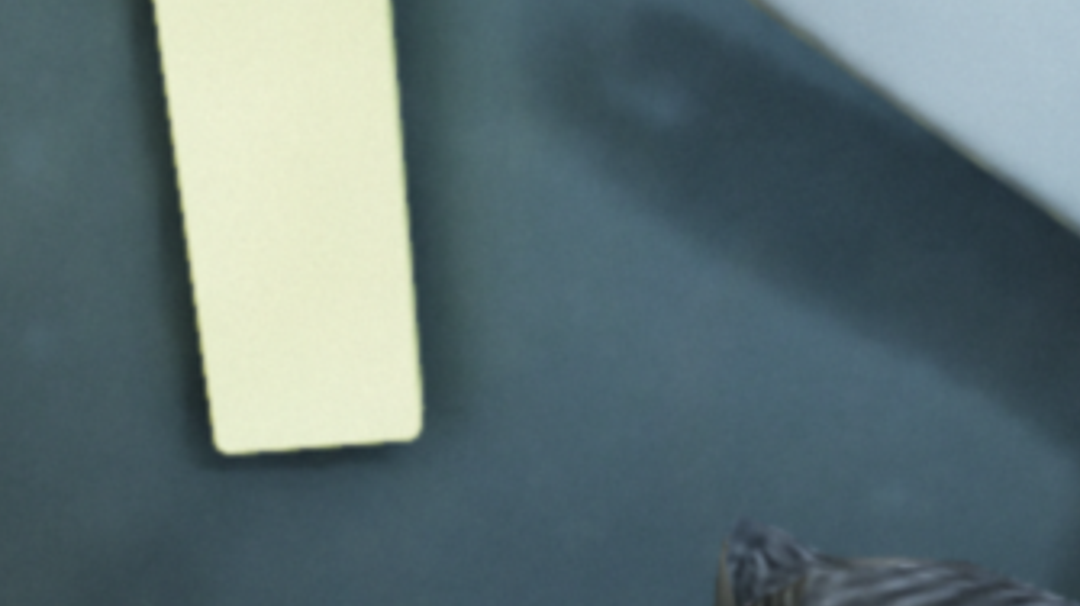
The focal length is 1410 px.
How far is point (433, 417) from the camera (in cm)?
18.6
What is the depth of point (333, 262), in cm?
16.8
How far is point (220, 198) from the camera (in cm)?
16.6
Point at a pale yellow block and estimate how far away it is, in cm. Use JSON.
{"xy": [278, 340], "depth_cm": 17.1}
